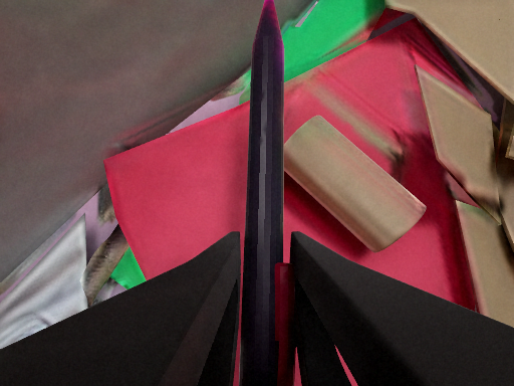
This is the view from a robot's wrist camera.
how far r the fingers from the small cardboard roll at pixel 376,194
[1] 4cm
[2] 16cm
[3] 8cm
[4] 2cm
3
